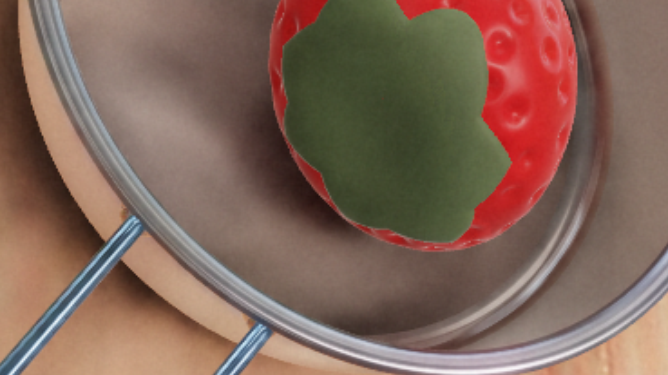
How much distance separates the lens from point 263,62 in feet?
0.591

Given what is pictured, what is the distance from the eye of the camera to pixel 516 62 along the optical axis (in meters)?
0.147

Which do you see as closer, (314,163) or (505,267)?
(314,163)

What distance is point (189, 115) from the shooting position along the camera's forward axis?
17.4 centimetres

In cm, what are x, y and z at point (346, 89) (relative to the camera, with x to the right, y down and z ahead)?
(0.2, -1.1, 15.2)

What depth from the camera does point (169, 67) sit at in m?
0.174

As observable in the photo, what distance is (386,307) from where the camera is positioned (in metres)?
0.177

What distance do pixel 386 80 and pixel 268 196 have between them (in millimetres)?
33

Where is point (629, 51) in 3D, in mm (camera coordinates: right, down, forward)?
(44, -20, 195)

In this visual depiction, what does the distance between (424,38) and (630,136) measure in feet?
0.191

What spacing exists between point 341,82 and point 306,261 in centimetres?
3.2

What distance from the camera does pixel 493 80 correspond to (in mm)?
147

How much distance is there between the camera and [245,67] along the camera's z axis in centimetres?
17.9

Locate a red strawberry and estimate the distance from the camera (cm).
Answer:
[471, 35], 14.5 cm

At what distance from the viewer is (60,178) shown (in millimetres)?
165

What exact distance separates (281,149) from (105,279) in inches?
1.19

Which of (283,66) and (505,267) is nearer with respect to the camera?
(283,66)
